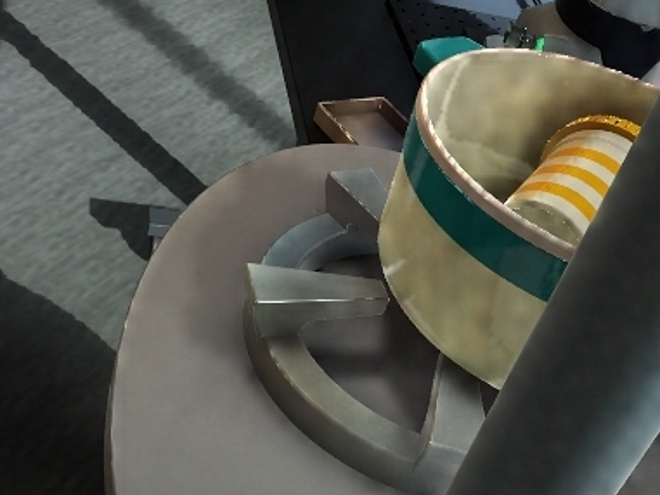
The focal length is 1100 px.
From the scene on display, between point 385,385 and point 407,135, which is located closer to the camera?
point 407,135

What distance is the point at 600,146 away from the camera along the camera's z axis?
14.33 inches

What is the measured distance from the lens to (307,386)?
0.325 metres

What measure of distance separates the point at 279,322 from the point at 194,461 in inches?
2.01

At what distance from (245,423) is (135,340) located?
1.74 inches

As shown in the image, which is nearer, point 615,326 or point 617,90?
point 615,326

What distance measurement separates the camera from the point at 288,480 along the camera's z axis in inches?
12.25

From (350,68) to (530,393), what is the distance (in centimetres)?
103.7

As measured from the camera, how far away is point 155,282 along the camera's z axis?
0.362 metres

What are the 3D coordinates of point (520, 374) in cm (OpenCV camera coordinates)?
(3.0, 2.0, 17.3)

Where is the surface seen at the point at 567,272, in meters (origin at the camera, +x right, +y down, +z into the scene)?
(0.035, 0.004, 0.163)

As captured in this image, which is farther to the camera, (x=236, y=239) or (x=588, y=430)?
(x=236, y=239)

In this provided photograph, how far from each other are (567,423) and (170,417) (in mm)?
174

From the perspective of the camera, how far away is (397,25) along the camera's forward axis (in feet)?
4.220

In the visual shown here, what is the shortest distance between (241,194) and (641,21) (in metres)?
0.703

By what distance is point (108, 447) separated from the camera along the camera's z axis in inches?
12.11

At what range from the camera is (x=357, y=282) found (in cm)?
34.7

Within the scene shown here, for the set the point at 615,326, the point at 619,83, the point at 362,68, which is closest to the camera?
the point at 615,326

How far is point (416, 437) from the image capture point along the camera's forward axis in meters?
0.321

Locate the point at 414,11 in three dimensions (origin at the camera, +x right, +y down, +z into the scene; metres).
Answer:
(0.102, -0.285, 1.318)

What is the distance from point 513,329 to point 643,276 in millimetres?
157

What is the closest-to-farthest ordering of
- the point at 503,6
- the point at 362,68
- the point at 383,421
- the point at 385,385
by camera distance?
the point at 383,421 < the point at 385,385 < the point at 362,68 < the point at 503,6

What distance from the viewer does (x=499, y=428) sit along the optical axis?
178 millimetres
